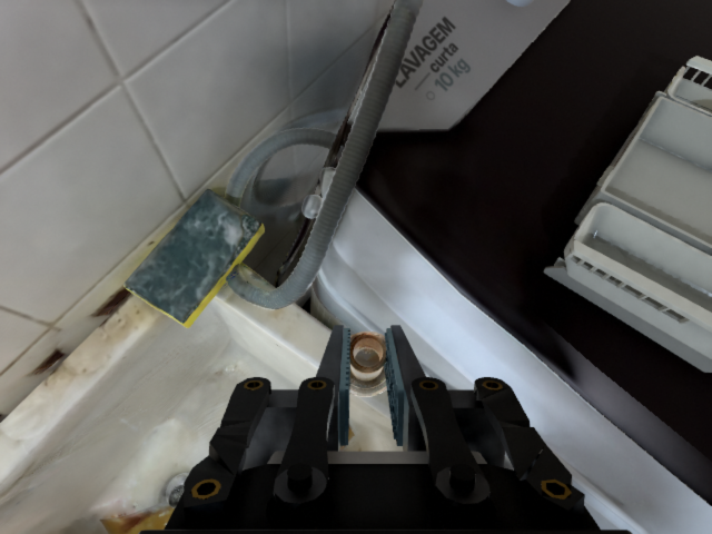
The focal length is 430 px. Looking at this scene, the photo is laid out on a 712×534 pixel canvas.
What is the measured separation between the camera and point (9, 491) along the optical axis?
1.206 ft

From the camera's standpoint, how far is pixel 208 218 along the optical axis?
1.358 feet

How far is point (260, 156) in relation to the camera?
434 millimetres

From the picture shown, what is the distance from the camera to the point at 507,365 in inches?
11.57

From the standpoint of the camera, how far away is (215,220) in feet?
1.358

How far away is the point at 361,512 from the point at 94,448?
1.590 feet

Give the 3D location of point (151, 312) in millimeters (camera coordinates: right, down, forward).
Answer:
(-191, 42, 406)

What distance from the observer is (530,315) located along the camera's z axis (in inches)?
11.66

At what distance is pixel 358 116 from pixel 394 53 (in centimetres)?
4.4

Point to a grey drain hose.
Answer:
(358, 147)

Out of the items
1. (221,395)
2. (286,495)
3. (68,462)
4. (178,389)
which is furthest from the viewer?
(221,395)

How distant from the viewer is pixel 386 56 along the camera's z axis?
0.920 feet

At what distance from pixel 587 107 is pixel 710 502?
0.298 m

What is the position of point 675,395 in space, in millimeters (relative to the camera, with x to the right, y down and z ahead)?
(212, 85, 287)

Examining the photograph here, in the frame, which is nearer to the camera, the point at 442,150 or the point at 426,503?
the point at 426,503

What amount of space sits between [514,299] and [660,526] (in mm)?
168

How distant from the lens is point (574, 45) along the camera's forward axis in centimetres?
38.8

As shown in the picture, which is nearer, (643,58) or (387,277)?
(387,277)
